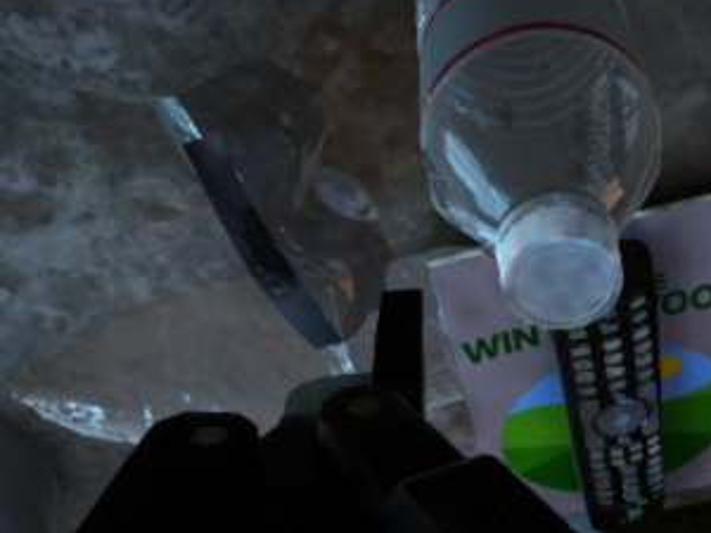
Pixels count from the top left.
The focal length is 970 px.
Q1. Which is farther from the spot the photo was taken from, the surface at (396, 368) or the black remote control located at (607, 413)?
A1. the black remote control located at (607, 413)

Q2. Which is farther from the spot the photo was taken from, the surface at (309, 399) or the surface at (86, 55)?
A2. the surface at (86, 55)

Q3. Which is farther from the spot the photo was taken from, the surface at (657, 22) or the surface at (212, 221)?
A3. the surface at (212, 221)

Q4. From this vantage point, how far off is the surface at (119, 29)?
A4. 39.3 cm

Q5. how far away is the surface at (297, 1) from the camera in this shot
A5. 38.1 cm

